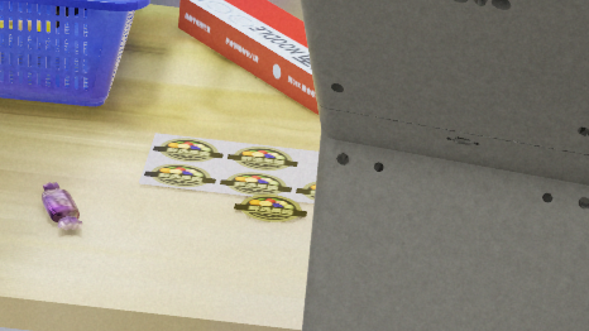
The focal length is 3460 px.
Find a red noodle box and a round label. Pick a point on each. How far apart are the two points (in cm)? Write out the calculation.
Red noodle box: at (257, 32), depth ≈ 294.9 cm
Round label: at (277, 210), depth ≈ 268.6 cm
Difference in the image plane ≈ 15.9 cm
Depth difference = 294.9 - 268.6 = 26.3 cm
Total distance = √(difference in the image plane² + depth difference²) = √(15.9² + 26.3²) = 30.7 cm
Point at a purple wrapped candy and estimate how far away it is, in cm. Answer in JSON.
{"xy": [62, 212], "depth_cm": 263.4}
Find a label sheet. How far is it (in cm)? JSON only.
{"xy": [180, 171], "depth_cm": 274.5}
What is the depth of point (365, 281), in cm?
214.2
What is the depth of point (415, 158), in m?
2.099
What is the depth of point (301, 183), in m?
2.737
